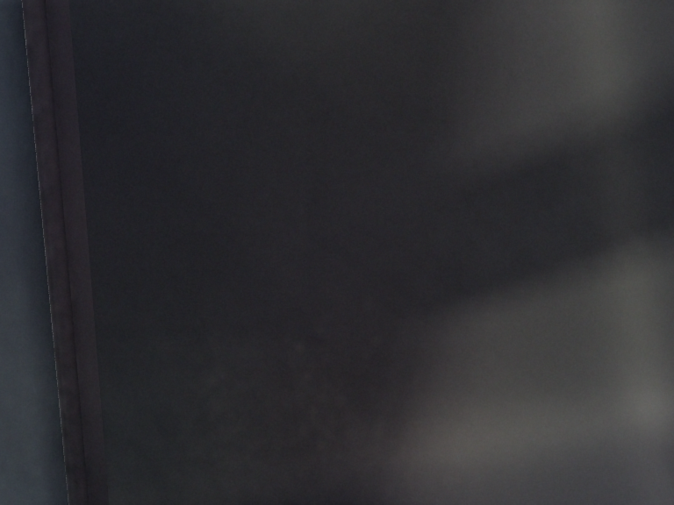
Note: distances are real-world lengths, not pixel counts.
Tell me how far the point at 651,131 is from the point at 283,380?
0.046 meters

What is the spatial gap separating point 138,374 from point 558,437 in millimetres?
46

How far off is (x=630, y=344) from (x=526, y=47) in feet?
0.111

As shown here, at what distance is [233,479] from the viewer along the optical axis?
0.395 ft

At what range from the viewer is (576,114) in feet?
0.351

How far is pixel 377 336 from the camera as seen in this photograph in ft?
0.376

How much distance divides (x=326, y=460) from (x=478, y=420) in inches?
0.68

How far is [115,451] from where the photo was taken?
0.393ft

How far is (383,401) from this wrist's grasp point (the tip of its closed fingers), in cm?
1.0

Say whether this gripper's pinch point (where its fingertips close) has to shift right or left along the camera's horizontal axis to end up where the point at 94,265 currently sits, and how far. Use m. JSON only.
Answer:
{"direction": "left", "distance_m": 0.022}

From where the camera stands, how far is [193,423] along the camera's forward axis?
0.388 feet

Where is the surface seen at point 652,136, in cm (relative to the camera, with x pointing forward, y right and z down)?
(10.7, 3.2, -1.2)

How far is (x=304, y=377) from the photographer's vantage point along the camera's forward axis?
116mm

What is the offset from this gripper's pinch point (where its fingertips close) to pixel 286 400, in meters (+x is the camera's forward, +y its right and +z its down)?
(0.001, -0.002, -0.005)

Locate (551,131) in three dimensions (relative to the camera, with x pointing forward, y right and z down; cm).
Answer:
(10.8, 2.2, -1.2)

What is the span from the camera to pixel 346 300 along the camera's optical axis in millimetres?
114

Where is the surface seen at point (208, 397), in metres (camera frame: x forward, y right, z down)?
(0.117, -0.014, 0.016)

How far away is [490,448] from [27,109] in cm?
6.3

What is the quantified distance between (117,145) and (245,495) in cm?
4.2

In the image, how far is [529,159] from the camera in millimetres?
108

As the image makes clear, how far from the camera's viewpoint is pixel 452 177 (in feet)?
0.358
